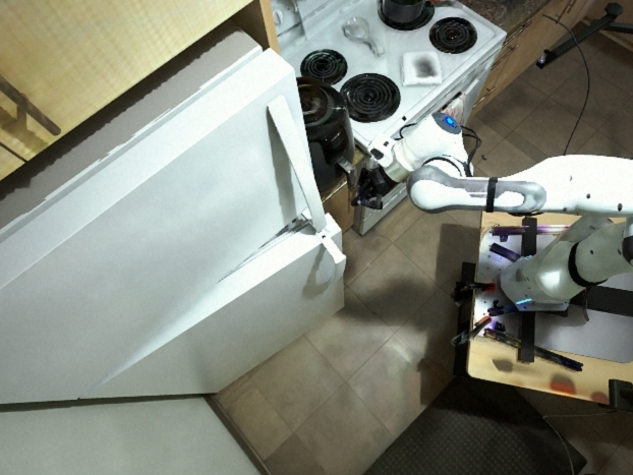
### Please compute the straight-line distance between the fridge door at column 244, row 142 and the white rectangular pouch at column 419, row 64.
around 111.9 cm

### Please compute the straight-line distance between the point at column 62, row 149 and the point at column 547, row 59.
around 126.1 cm

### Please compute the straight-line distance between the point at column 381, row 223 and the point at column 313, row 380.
around 93.7 cm

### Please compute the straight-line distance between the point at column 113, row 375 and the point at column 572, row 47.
around 156.0 cm

